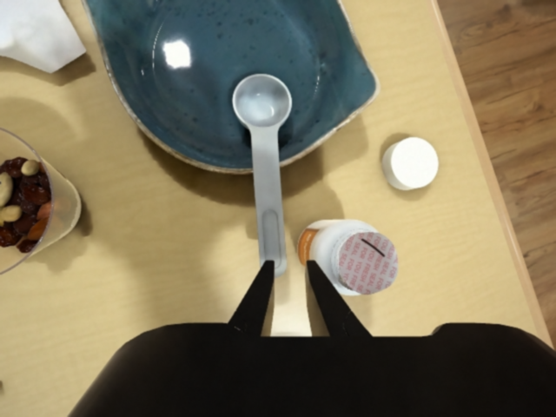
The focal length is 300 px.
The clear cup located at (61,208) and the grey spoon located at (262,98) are 16 cm apart.
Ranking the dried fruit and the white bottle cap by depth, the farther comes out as the white bottle cap.
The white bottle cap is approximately 5 cm in width.
